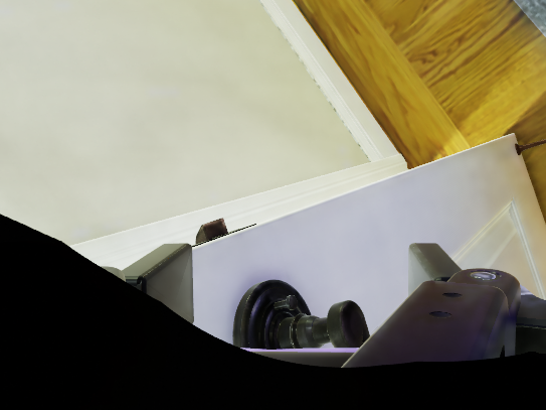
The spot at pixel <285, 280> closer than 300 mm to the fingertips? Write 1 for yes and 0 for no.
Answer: 1
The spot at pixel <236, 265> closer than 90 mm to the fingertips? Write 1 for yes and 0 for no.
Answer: 0
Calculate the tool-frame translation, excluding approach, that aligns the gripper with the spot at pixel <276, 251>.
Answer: 25 mm left / 30 mm down
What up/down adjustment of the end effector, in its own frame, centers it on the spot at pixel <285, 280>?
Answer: 47 mm down
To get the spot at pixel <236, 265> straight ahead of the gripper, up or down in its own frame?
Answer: down
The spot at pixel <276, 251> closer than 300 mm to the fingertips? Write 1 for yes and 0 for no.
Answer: 1
